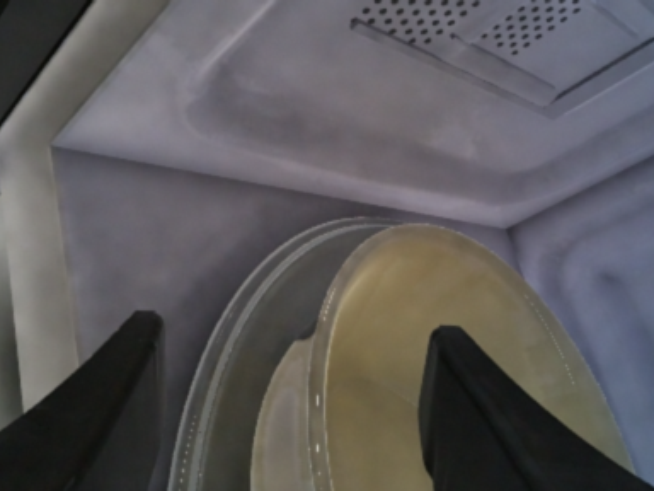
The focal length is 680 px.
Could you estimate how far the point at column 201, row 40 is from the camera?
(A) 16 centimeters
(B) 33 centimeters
A
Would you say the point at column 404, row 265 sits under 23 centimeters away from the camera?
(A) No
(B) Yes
B
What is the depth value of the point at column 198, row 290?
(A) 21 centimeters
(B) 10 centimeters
A
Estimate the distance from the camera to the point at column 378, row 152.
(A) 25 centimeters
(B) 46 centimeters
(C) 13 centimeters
A
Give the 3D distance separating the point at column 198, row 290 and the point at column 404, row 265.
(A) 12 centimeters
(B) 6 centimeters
B
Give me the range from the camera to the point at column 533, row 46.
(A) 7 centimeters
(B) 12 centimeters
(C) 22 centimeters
C
